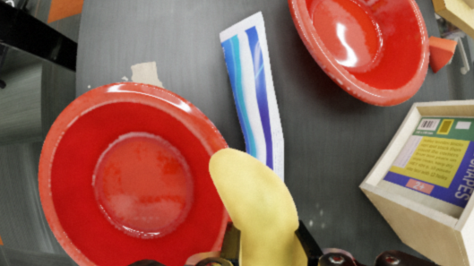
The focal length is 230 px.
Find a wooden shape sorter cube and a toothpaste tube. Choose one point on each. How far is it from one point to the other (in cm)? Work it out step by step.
Wooden shape sorter cube: pixel (454, 168), depth ≈ 14.8 cm
Toothpaste tube: pixel (240, 65), depth ≈ 17.3 cm
Gap across the image ≈ 21.3 cm
Depth gap = 17.3 - 14.8 = 2.5 cm
Distance = √(gap across the image² + depth gap²) = √(21.3² + 2.5²) = 21.4 cm
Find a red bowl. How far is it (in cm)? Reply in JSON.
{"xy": [362, 8], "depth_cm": 21.6}
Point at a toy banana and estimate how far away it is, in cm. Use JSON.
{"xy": [252, 185], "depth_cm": 8.8}
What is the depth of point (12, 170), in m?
0.769
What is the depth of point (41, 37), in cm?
31.4
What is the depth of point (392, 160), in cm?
23.4
